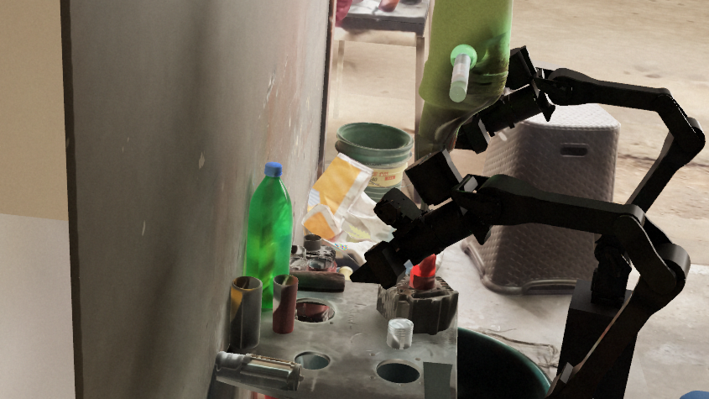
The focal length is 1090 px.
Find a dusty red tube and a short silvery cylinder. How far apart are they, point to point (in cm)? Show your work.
Dusty red tube: at (283, 317), depth ≈ 196.4 cm
Short silvery cylinder: at (404, 337), depth ≈ 195.2 cm
Difference across the image ≈ 21.9 cm
Depth difference = 196.4 - 195.2 = 1.2 cm
Total distance = √(difference across the image² + depth difference²) = √(21.9² + 1.2²) = 21.9 cm
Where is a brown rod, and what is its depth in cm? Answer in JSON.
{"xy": [306, 281], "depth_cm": 212.4}
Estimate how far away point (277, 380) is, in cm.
179.0
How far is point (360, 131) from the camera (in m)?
3.381
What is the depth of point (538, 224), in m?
2.949
